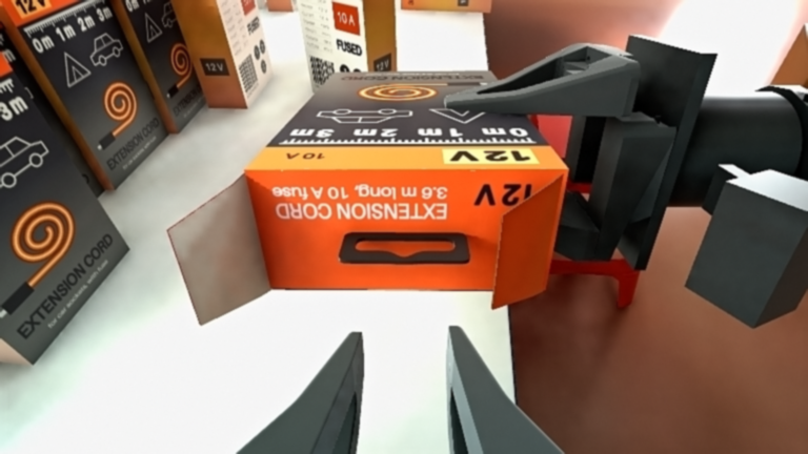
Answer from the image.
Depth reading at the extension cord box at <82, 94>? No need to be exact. 36 centimetres
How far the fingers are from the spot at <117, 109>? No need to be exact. 42 centimetres
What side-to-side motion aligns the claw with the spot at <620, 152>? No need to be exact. right: 9 centimetres
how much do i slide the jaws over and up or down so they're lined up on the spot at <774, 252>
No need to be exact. right: 11 centimetres / up: 2 centimetres
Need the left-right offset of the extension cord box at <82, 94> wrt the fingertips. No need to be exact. left: 29 centimetres
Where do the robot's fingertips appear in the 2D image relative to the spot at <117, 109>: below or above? below
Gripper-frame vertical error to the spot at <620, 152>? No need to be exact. up: 2 centimetres
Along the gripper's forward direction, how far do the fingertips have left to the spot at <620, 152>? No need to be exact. 9 centimetres
